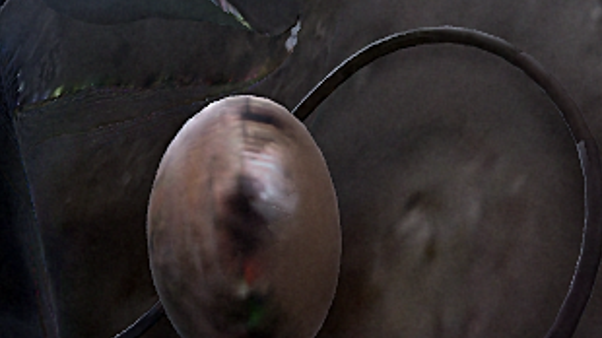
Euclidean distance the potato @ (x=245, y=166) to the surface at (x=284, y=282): 3.1 centimeters
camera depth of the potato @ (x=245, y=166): 19.1 centimeters
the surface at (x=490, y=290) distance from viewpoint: 19.6 centimeters
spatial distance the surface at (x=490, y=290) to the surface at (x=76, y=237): 19.8 centimeters
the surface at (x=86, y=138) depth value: 36.0 centimeters
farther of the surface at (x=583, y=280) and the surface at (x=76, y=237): The surface at (x=76, y=237)
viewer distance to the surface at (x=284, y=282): 18.4 centimeters
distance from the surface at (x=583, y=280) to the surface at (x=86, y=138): 25.5 centimeters
